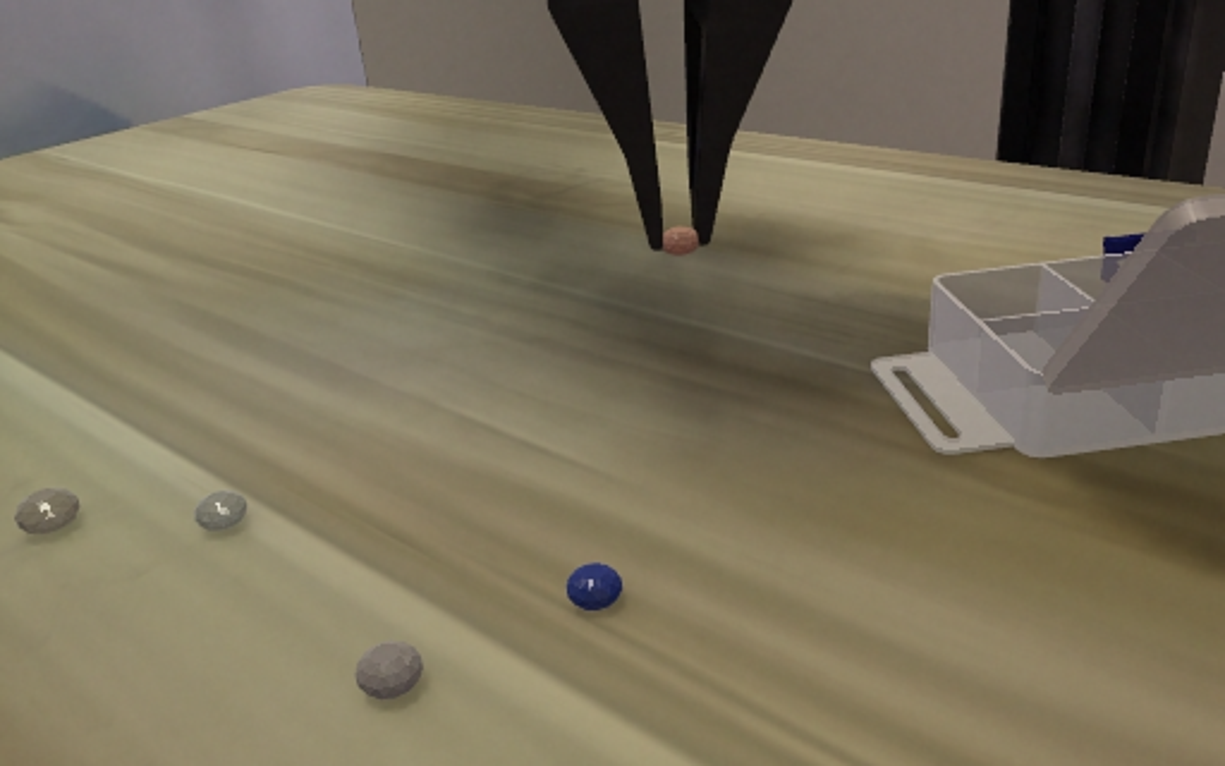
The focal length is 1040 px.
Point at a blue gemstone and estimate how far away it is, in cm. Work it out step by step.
Location: (582, 587)
Opposite edges: (567, 586), (621, 586)
Span in the image = 621 - 567 = 54 px
Physical span ≈ 1.1 cm
Distance from the camera = focal length × physical span / span in the image = 1040 × 1.1 / 54 = 21.2 cm
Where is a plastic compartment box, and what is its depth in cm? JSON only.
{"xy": [1147, 384], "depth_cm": 23.6}
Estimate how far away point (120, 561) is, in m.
0.235
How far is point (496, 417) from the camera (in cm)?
28.1
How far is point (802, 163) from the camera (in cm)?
47.2
